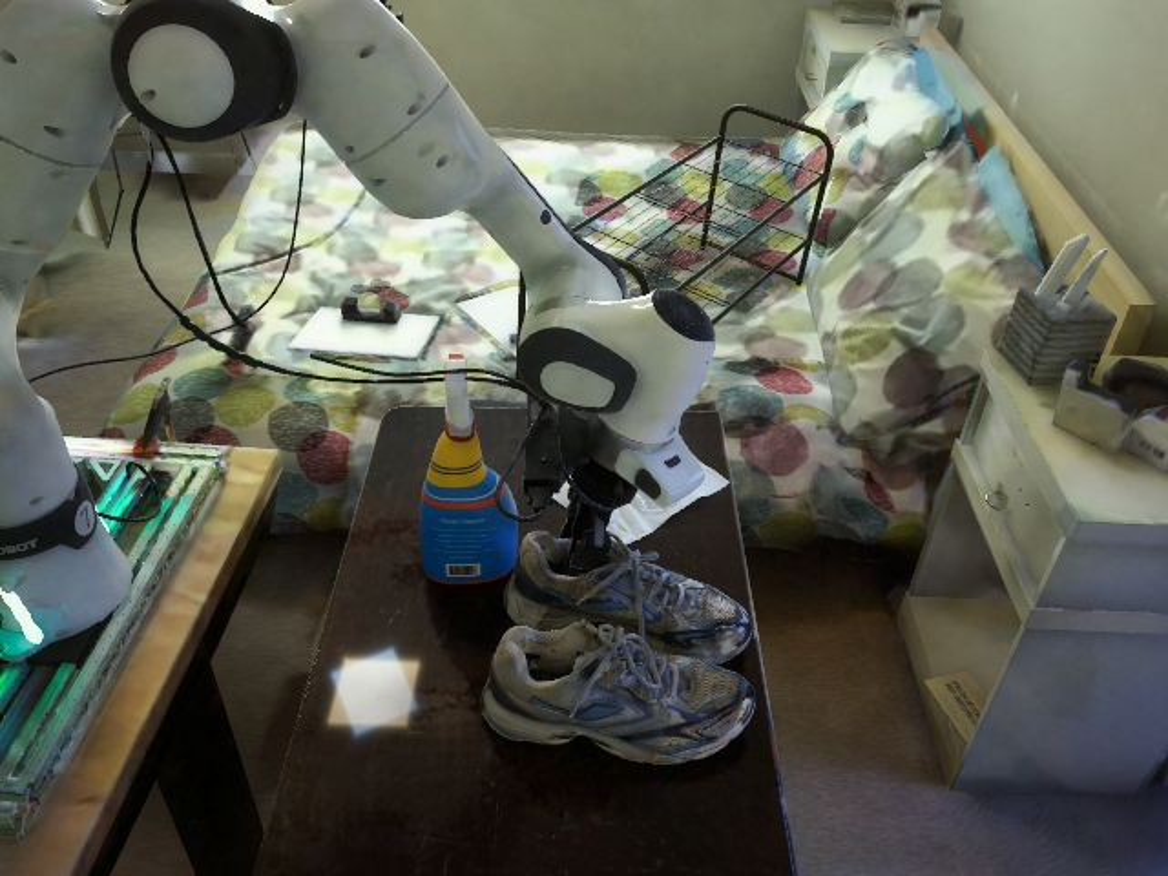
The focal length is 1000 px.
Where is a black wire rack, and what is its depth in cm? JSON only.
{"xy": [637, 276], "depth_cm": 178.5}
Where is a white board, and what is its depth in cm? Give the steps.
Position in the image: (371, 338)
Opposite edges: (301, 328), (428, 339)
Apparent size = √((428 − 301)² + (339 − 328)²) = 127 px
Actual size ≈ 29.5 cm
Distance = focal length × actual size / apparent size = 1000 × 29.5 / 127 = 232.3 cm
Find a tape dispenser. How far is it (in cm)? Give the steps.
Position in the image: (369, 302)
Opposite edges: (341, 304), (401, 310)
Apparent size = √((401 − 341)² + (310 − 304)²) = 60 px
Actual size ≈ 13.7 cm
Distance = focal length × actual size / apparent size = 1000 × 13.7 / 60 = 228.3 cm
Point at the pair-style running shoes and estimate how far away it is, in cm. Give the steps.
Position in the image: (515, 701)
Opposite edges: (491, 670), (751, 714)
Apparent size = √((751 − 491)² + (714 − 670)²) = 264 px
Actual size ≈ 25.9 cm
Distance = focal length × actual size / apparent size = 1000 × 25.9 / 264 = 98.1 cm
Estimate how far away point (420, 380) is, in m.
1.046
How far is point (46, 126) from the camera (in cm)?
73.7
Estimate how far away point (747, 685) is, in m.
0.994
